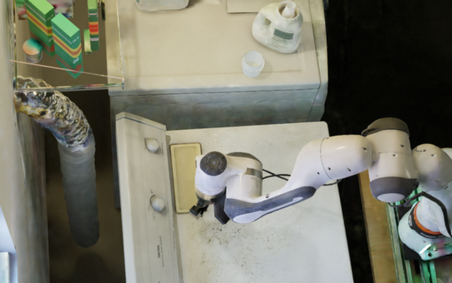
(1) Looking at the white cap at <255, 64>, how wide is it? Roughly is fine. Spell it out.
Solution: eight centimetres
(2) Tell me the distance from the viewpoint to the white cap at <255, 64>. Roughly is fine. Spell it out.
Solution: three hundred one centimetres
